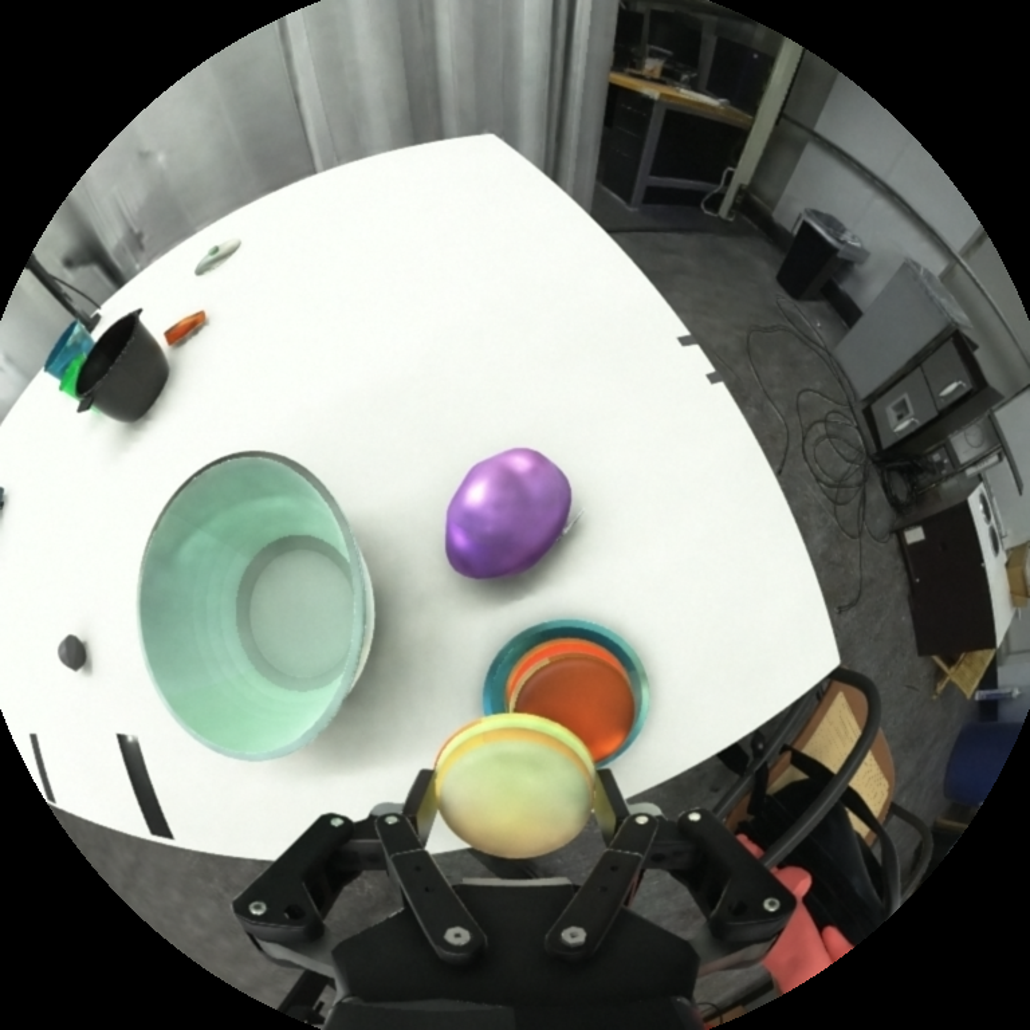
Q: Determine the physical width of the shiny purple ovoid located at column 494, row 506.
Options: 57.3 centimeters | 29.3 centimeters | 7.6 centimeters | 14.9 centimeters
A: 7.6 centimeters
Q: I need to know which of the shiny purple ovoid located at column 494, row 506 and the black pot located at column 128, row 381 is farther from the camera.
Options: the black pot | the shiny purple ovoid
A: the black pot
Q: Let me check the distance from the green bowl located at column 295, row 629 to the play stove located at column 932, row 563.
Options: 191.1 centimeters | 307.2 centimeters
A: 191.1 centimeters
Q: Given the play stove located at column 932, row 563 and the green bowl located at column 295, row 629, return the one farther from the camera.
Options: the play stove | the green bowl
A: the play stove
